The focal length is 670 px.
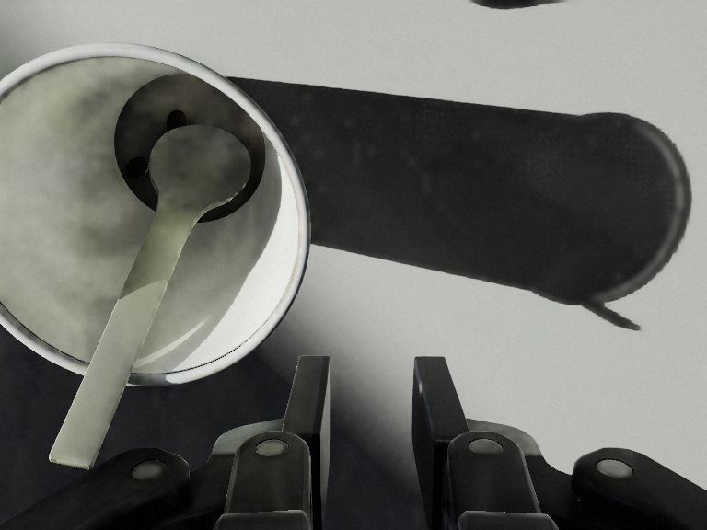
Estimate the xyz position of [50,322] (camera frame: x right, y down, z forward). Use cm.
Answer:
(-8.3, 1.6, 18.3)

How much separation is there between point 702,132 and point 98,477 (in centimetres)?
28.3

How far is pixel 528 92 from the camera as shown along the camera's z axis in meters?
0.276

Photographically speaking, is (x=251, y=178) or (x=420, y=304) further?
(x=420, y=304)

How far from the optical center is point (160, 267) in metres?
0.200

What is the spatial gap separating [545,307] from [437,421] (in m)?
0.208

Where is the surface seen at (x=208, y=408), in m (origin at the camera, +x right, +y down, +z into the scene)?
(-0.069, 0.068, 0.315)

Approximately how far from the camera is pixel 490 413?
33.0 centimetres

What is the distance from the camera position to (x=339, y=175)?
0.924 ft

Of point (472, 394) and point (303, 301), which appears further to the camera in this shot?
point (472, 394)

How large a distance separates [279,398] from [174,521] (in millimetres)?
222

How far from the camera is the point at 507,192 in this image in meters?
0.291

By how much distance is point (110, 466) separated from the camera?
0.101 m

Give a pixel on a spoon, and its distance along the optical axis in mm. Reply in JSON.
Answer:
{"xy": [189, 183], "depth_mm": 246}

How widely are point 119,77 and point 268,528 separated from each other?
0.175 m

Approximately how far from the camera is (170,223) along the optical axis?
0.703ft

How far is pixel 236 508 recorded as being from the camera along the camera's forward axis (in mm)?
90

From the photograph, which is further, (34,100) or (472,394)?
(472,394)
